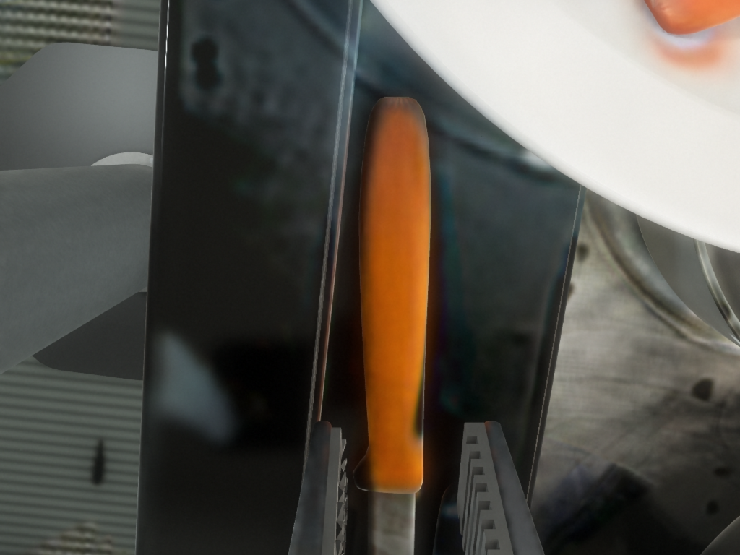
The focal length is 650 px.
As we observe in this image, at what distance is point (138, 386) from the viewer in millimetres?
1078

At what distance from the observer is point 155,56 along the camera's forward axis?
0.954 m

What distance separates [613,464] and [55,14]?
0.990 m

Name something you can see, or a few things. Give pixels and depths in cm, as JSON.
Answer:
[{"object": "orange knife", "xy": [406, 274], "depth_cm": 15.6}]

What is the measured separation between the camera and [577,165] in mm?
98

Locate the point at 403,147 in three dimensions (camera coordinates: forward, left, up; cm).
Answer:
(15.0, -0.8, 3.0)

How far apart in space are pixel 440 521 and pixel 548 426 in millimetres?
188

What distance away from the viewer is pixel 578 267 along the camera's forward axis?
32.7 centimetres

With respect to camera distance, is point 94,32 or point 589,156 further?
point 94,32

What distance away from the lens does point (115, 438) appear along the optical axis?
3.596ft

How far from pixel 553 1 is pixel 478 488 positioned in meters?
0.083

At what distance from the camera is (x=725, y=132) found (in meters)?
0.103

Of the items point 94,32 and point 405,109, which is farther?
point 94,32

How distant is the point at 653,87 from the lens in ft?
0.331

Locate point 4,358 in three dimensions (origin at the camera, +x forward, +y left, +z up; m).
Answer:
(0.505, 0.283, -0.063)

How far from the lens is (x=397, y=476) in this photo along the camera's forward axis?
167 millimetres

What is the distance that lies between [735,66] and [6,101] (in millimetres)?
1073

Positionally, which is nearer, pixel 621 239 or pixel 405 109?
pixel 405 109
